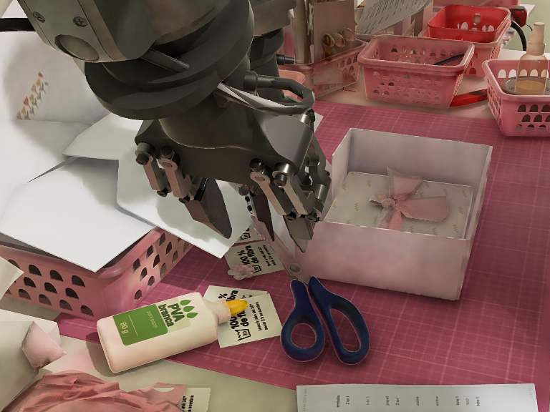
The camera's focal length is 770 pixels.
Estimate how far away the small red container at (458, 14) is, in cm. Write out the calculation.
Physical span ≈ 11.8 cm
Edges: (430, 20), (503, 26)
Span in pixels = sqrt((503 - 430)^2 + (26 - 20)^2) = 73 px
Distance = focal length * physical span / span in pixels = 770 * 11.8 / 73 = 124.5 cm
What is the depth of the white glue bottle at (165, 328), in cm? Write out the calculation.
Physical span ≈ 11.8 cm
Edges: (102, 347), (229, 310)
Span in pixels = sqrt((229 - 102)^2 + (347 - 310)^2) = 132 px
Distance = focal length * physical span / span in pixels = 770 * 11.8 / 132 = 68.8 cm
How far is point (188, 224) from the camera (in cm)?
74.6
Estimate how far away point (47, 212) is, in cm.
70.1
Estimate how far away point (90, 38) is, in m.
0.27
